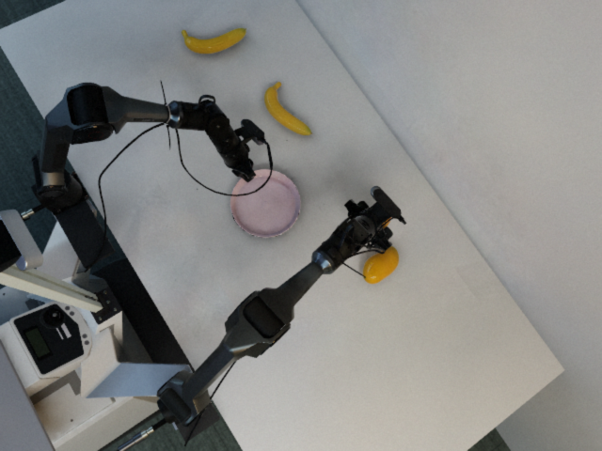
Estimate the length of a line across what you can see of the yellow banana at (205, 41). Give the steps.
True span: about 15.7 cm
Edges: (184, 42), (240, 40)
Span in the image = sqrt((240 - 184)^2 + (42 - 40)^2) = 56 px
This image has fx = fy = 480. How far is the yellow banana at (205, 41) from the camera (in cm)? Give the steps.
Depth = focal length * true span / span in the image = 480 * 15.7 / 56 = 134.6 cm
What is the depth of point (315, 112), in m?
1.358
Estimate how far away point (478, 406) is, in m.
1.206
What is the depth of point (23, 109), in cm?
204.7
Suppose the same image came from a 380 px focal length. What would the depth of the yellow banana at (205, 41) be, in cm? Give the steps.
Depth = focal length * true span / span in the image = 380 * 15.7 / 56 = 106.5 cm
